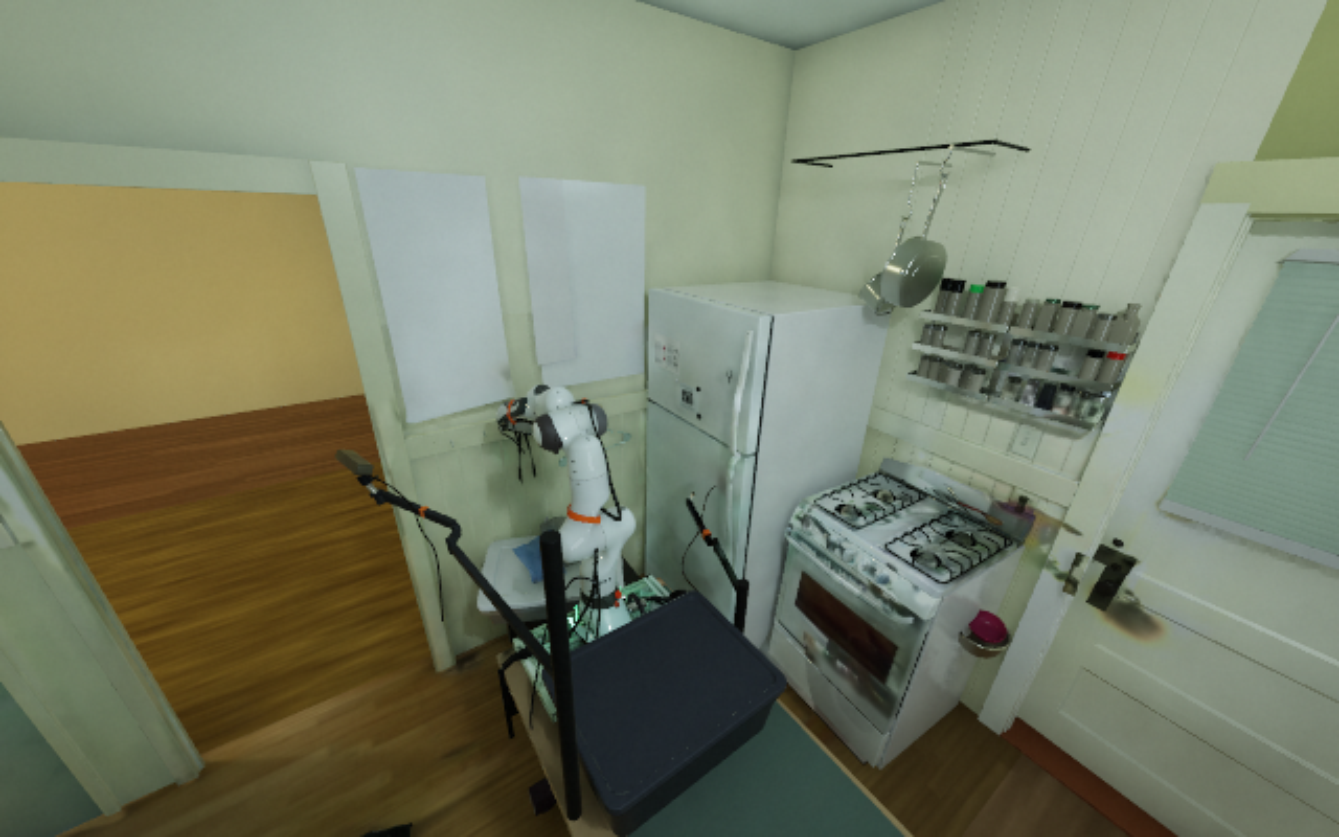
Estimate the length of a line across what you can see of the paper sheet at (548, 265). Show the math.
True span ≈ 69.9 cm
Edge pixels: (540, 177), (558, 361)
Span in the image = √((558 − 540)² + (361 − 177)²) = 185 px
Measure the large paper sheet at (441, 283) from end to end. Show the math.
True span ≈ 80.7 cm
Edge pixels: (419, 172), (466, 407)
Span in the image = √((466 − 419)² + (407 − 172)²) = 240 px
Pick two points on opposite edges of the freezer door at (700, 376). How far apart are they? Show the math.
True span ≈ 52.8 cm
Edge pixels: (695, 426), (710, 301)
Span in the image = √((710 − 695)² + (426 − 301)²) = 126 px
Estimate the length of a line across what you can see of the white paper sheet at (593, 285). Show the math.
True span ≈ 81.0 cm
Edge pixels: (593, 182), (593, 380)
Span in the image = 380 − 182 = 198 px
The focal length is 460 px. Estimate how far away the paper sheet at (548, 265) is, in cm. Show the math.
Depth = focal length × true span ÷ span in the image = 460 × 69.9 ÷ 185 = 173.8 cm
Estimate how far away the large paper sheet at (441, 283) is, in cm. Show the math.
Depth = focal length × true span ÷ span in the image = 460 × 80.7 ÷ 240 = 154.7 cm
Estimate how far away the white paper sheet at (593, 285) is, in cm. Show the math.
Depth = focal length × true span ÷ span in the image = 460 × 81.0 ÷ 198 = 188.2 cm
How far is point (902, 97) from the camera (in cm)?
179.6
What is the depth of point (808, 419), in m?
1.88
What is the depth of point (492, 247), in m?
1.70
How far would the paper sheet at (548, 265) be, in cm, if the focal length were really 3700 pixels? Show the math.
Depth = focal length × true span ÷ span in the image = 3700 × 69.9 ÷ 185 = 1398.0 cm
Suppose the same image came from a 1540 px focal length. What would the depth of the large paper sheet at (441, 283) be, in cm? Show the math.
Depth = focal length × true span ÷ span in the image = 1540 × 80.7 ÷ 240 = 517.8 cm
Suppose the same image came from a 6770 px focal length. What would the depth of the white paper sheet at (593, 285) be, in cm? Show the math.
Depth = focal length × true span ÷ span in the image = 6770 × 81.0 ÷ 198 = 2769.5 cm
